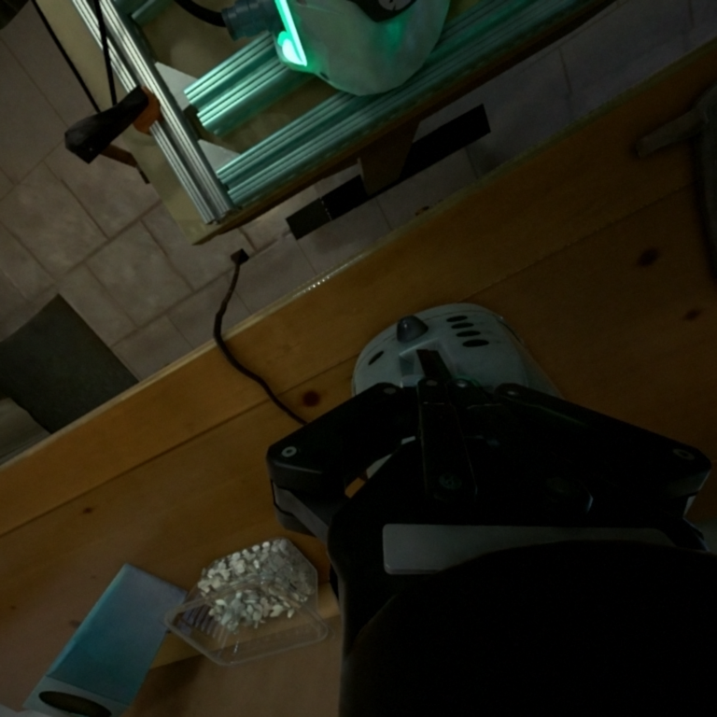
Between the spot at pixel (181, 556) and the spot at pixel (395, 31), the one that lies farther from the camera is the spot at pixel (181, 556).
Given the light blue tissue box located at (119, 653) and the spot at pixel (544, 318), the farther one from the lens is the light blue tissue box located at (119, 653).
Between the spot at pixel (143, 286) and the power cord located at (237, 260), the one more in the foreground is the power cord located at (237, 260).
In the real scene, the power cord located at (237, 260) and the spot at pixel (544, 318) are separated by 443 mm, point to point.
